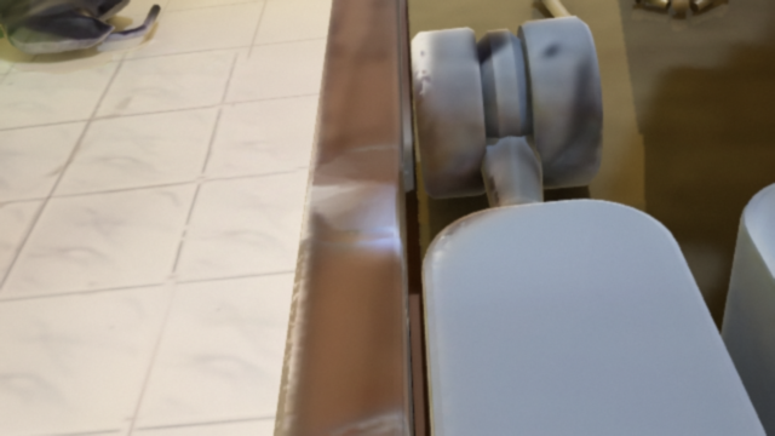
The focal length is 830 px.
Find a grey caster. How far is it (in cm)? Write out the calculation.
Pixel: (515, 132)
Edge pixels: (416, 124), (603, 104)
Apparent size = √((603 − 416)² + (124 − 104)²) = 188 px
Real size ≈ 4.1 cm
Depth = focal length × real size / apparent size = 830 × 4.1 / 188 = 18.1 cm
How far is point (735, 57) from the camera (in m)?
0.252
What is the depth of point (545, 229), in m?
0.120
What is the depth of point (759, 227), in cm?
11.4
